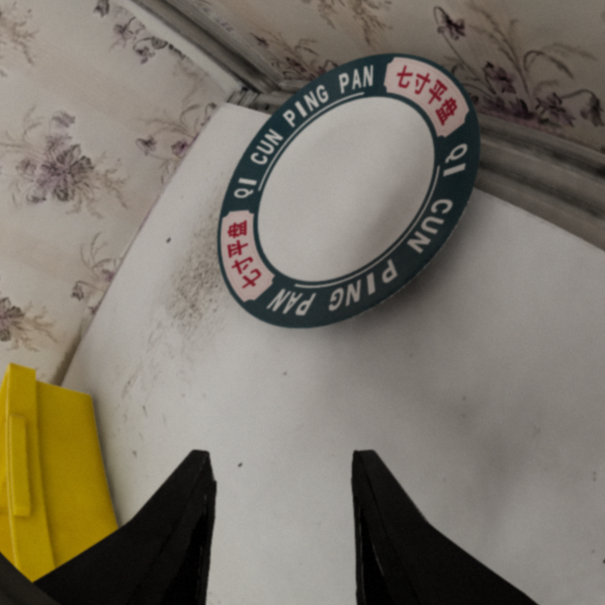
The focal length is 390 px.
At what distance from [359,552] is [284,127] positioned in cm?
26.2

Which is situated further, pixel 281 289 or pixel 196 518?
pixel 281 289

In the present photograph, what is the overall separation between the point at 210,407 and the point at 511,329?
187 millimetres

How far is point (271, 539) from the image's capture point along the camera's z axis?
184mm

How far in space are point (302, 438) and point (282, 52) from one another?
1.155 feet

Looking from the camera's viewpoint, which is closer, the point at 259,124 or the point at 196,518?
the point at 196,518

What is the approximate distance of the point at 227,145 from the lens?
0.339 metres

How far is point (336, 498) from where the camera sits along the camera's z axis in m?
0.169

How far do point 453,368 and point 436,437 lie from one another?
0.030m

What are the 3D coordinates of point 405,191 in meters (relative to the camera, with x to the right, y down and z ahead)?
(0.053, -0.056, 0.190)

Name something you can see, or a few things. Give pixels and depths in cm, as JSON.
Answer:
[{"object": "white plate", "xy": [356, 204], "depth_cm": 20.9}]

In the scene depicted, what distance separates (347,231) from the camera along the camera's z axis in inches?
8.17

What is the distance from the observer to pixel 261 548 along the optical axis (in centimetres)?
18.5

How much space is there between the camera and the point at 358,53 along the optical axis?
26.8cm

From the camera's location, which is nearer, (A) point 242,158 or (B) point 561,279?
(B) point 561,279

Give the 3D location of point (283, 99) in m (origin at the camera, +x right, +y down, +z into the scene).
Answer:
(-0.017, -0.189, 0.331)

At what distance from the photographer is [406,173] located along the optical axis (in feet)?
0.631

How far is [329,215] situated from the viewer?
8.65 inches
